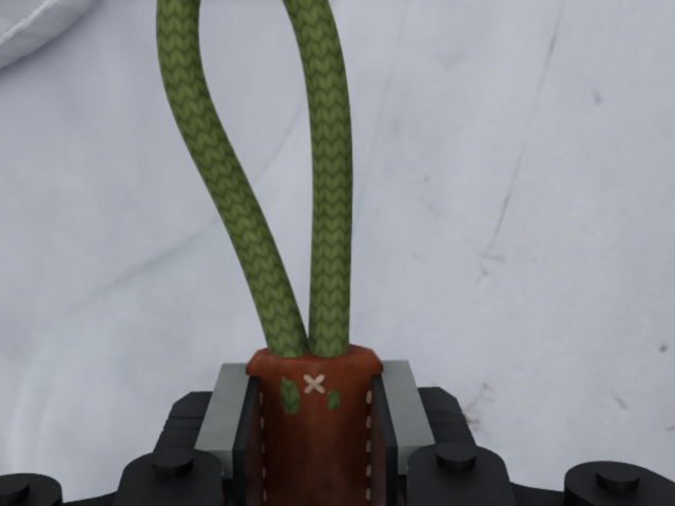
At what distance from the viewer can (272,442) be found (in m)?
0.149

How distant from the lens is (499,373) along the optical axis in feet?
0.746

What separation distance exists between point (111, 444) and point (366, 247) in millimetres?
87

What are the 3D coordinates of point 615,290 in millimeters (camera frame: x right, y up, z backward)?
(67, -9, -221)

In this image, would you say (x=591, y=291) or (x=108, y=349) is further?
(x=108, y=349)

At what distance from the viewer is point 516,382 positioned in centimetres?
22.7

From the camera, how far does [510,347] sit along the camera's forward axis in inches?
8.91

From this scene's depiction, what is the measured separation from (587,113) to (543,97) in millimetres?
11

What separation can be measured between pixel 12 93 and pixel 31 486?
15.8 centimetres

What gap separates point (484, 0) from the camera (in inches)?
8.64

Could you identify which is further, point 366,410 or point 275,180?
point 275,180

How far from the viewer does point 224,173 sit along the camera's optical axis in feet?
0.472

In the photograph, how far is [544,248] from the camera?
0.223 meters

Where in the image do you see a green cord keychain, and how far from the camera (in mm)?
[328, 432], 146 mm

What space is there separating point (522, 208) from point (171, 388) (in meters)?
0.102

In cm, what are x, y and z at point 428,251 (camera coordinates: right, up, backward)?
(2.3, 0.0, -22.7)

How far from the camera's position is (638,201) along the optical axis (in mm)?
218
